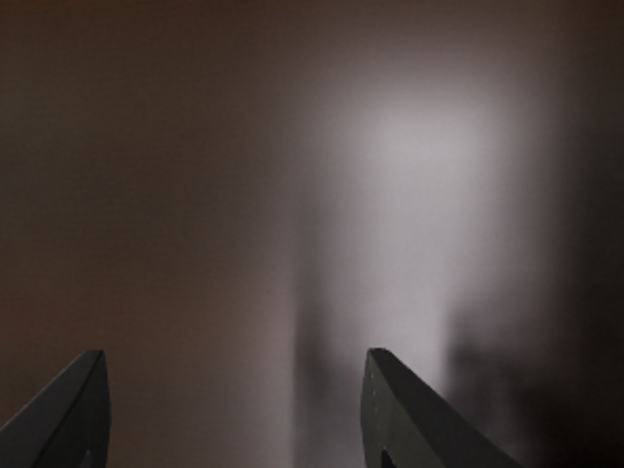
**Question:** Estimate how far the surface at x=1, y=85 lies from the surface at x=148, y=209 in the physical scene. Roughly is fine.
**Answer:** 7 cm

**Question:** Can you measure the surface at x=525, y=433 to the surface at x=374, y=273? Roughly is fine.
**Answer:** 5 cm

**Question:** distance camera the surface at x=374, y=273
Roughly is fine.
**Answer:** 18 cm

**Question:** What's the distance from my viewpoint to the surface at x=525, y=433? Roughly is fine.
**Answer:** 18 cm

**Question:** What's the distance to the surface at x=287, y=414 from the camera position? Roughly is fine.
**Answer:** 19 cm

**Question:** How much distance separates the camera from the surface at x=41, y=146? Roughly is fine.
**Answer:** 21 cm

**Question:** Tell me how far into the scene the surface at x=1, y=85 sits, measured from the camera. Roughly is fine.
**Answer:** 21 cm

